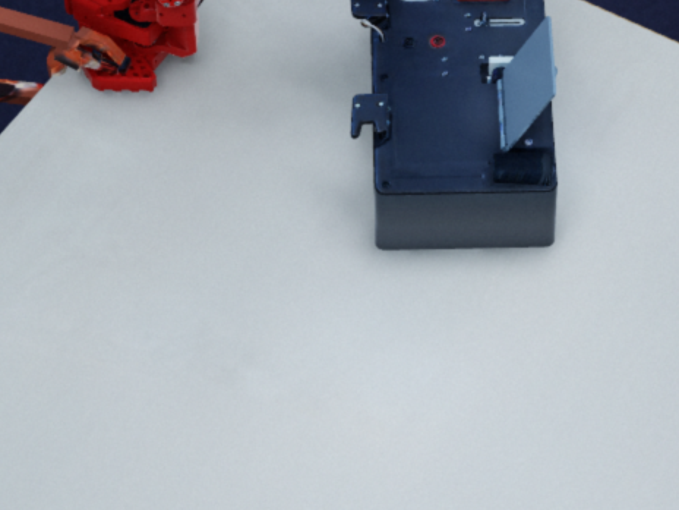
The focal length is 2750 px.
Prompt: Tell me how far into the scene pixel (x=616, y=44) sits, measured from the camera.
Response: 2.52 metres.

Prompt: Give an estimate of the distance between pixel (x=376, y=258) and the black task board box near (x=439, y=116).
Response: 0.13 metres.

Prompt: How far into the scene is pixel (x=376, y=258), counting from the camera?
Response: 2.38 metres.

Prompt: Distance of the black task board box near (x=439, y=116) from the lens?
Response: 2.37 metres.

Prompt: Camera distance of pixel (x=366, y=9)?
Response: 2.41 metres.

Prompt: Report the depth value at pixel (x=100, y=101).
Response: 2.49 metres.

